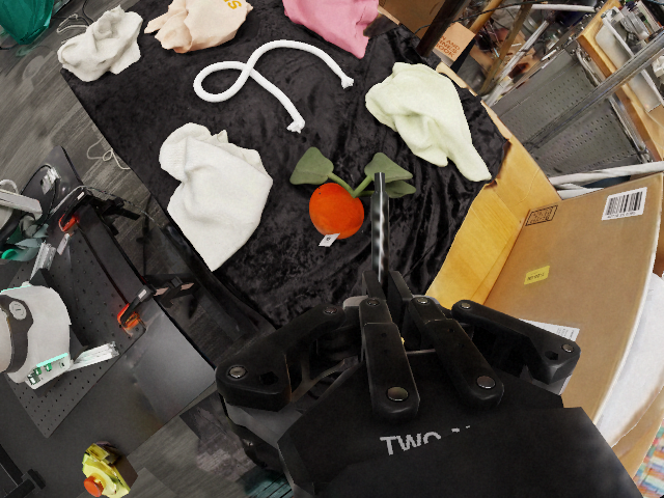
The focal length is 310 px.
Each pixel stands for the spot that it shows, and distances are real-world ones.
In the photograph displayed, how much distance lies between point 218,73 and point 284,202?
0.916 feet

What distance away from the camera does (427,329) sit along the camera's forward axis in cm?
10.2

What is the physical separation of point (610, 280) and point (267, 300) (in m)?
0.476

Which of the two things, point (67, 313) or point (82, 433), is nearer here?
point (67, 313)

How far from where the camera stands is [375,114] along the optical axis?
47.7 centimetres

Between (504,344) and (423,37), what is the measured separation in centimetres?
57.4

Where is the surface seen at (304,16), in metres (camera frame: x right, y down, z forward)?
(-0.052, -0.439, 0.458)

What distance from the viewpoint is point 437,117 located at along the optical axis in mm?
448

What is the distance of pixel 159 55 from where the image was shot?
0.448 metres

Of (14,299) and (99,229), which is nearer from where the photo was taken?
(14,299)

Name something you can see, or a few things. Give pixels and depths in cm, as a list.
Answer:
- dark spiral rod [378, 197]: 16.3 cm
- white towel [222, 176]: 39.5 cm
- orange plushie [347, 218]: 40.9 cm
- peach cloth [186, 34]: 42.4 cm

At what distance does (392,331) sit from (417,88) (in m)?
0.488

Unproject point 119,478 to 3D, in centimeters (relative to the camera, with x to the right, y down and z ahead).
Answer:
(-40.7, 44.1, 36.6)

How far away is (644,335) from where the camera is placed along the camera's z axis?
0.207 m

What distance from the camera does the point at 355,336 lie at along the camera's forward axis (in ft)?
0.394

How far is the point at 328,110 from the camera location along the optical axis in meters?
0.484

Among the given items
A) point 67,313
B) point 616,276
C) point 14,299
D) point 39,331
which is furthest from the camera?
point 67,313

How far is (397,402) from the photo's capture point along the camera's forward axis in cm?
6.6
